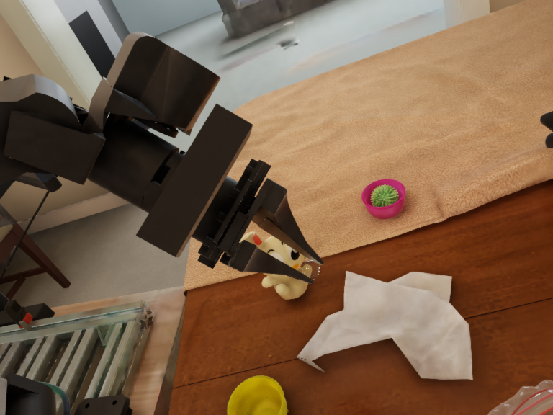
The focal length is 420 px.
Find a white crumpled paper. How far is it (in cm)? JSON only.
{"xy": [403, 317], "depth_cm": 44.4}
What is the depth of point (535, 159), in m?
0.532
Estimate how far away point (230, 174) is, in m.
0.827
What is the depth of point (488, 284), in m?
0.463
